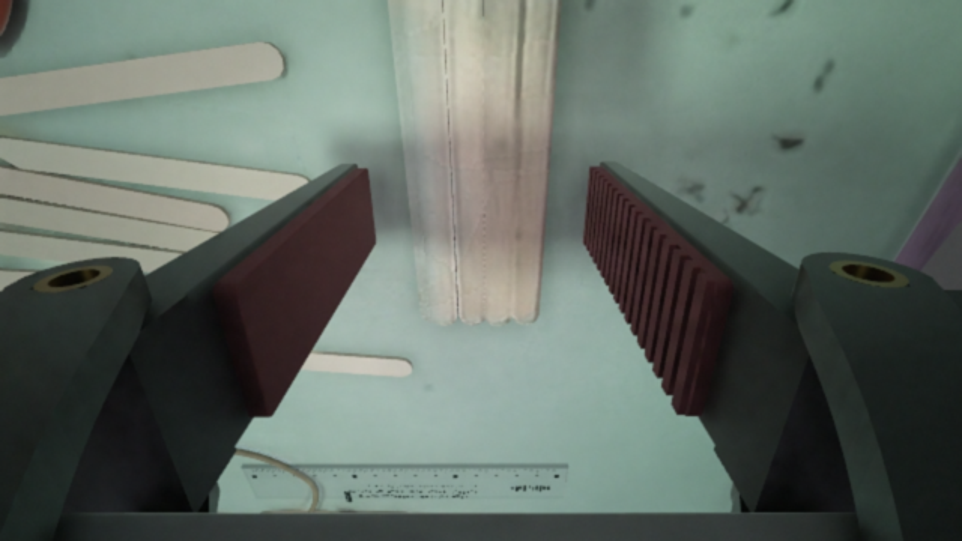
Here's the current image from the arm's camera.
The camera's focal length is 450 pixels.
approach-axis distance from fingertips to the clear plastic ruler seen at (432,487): 1.6 in
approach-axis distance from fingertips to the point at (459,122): 0.6 in
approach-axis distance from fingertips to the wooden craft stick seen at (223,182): 0.8 in
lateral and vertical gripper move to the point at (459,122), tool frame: left 0.2 in; up 0.8 in
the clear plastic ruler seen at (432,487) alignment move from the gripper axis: left 1.0 in; down 6.3 in
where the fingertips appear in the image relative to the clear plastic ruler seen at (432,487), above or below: above
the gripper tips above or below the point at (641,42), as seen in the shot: below
